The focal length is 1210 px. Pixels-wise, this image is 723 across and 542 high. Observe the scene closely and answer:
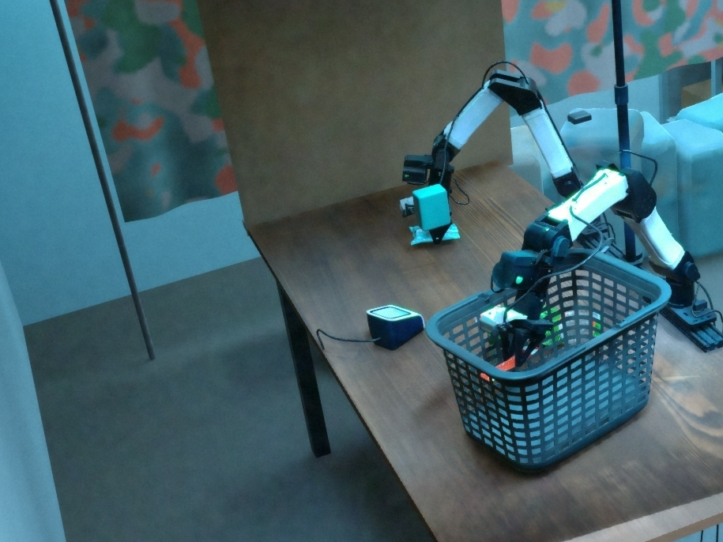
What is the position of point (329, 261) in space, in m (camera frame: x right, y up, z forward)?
(-0.087, 0.026, 3.236)

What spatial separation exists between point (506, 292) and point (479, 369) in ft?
0.977

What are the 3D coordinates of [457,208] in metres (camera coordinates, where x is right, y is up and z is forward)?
(0.269, 0.175, 3.394)

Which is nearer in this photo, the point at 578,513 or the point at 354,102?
the point at 578,513

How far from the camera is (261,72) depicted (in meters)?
3.283

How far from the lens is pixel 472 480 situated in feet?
7.713

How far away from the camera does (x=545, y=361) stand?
2563 mm

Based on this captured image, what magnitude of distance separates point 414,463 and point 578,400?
36.6cm

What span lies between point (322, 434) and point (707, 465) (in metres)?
1.598

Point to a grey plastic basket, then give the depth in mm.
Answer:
[564, 410], 2461 mm

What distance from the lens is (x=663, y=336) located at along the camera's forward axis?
2.688 m

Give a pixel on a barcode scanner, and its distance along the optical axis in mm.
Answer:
(391, 333), 2767 mm

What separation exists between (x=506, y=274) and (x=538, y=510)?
44.6 cm

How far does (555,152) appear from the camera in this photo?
3.039 m

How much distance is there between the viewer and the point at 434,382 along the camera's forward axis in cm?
266.3

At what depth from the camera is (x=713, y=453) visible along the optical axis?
231.3cm

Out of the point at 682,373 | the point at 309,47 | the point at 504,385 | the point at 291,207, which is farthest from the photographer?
the point at 291,207

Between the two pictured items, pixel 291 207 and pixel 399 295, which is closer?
pixel 399 295

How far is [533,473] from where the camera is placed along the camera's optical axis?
7.684 feet
